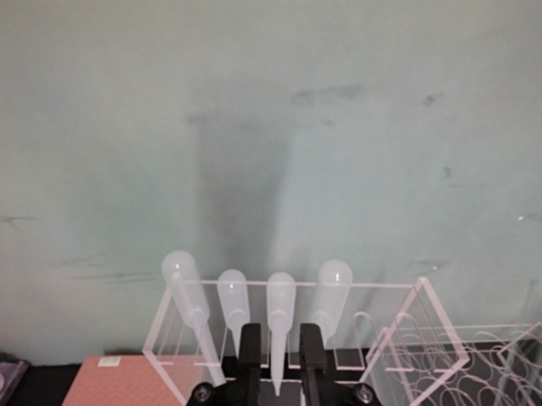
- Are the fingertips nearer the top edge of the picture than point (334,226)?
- No
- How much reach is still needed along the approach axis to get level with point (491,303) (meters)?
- 0.11 m
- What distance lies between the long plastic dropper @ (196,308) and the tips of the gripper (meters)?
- 0.04 m
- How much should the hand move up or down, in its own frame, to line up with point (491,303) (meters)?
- Down: 0.08 m
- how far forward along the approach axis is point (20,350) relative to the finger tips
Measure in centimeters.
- 11 cm
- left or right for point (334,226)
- Right
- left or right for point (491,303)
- Right
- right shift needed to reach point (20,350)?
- No
